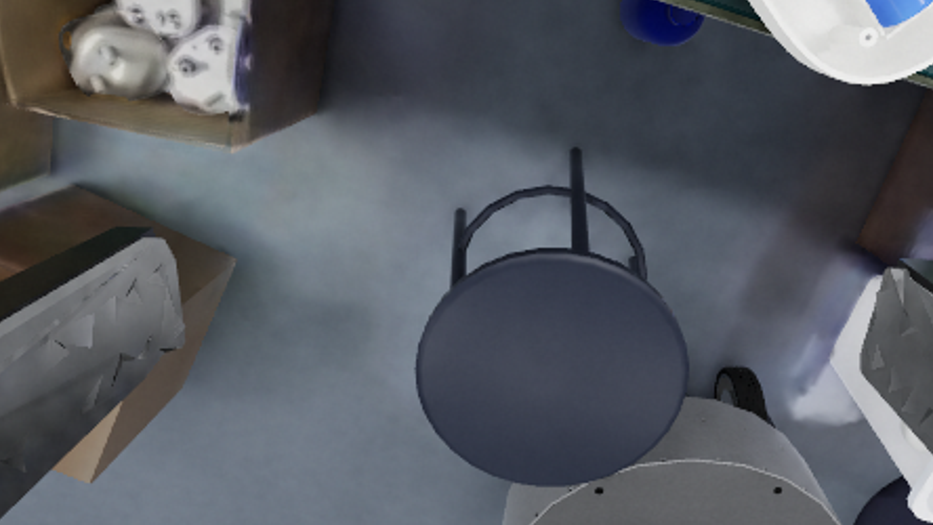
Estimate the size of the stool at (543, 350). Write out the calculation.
Physical span ≈ 38.3 cm
Opposite edges: (474, 218), (609, 474)
Span in the image = √((609 - 474)² + (474 - 218)²) = 289 px
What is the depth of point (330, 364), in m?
1.136
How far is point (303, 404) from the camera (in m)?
1.165
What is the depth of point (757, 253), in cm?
106.5
